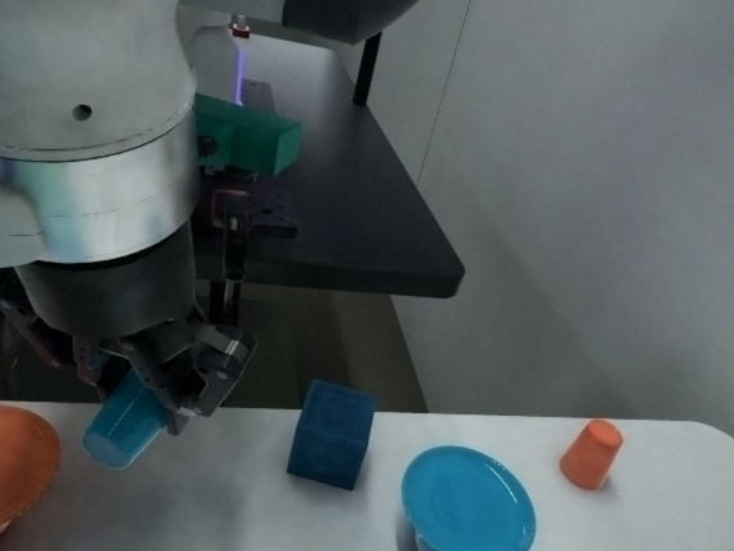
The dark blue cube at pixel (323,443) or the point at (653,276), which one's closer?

The dark blue cube at pixel (323,443) is in front.

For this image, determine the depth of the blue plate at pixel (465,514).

It's about 40.0 cm away.

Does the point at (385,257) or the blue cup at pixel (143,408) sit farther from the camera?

That would be the point at (385,257).

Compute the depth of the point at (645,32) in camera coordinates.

Estimated at 81.8 cm.

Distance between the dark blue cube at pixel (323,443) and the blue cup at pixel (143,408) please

Estimated: 13.9 cm.

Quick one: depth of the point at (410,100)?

187.7 cm or so.

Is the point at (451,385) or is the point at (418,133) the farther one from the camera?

My answer is the point at (418,133).

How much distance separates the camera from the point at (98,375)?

Close to 33.2 cm.

